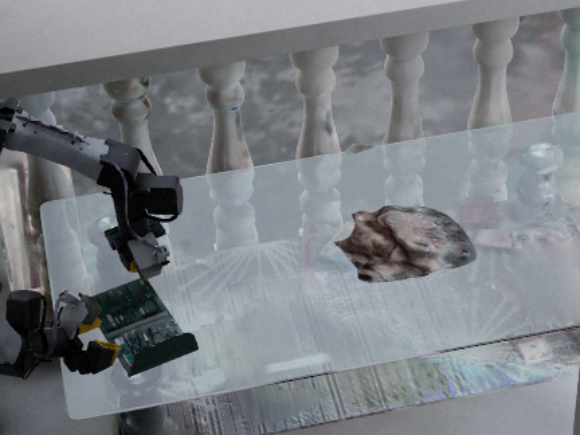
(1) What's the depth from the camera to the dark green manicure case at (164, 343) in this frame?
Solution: 9 feet.
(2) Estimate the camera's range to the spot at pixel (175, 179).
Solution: 9 feet.
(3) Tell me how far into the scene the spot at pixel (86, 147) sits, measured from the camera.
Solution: 9 feet.
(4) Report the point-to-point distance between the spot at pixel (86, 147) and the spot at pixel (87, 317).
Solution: 1 foot.
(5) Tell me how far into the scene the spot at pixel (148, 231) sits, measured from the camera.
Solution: 9 feet.
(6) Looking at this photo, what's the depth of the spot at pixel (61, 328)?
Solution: 9 feet.
